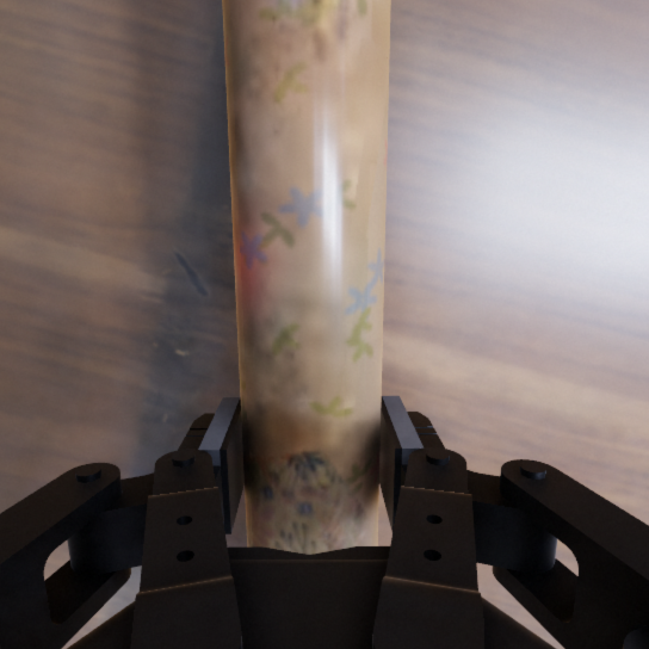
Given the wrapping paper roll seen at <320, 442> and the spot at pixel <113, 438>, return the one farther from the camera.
The spot at pixel <113, 438>
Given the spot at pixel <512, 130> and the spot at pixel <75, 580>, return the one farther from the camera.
The spot at pixel <512, 130>
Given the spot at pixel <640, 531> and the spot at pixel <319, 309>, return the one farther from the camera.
The spot at pixel <319, 309>
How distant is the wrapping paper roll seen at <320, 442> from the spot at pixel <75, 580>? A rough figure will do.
0.06 m
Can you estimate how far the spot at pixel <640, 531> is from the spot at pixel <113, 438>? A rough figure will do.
0.17 m
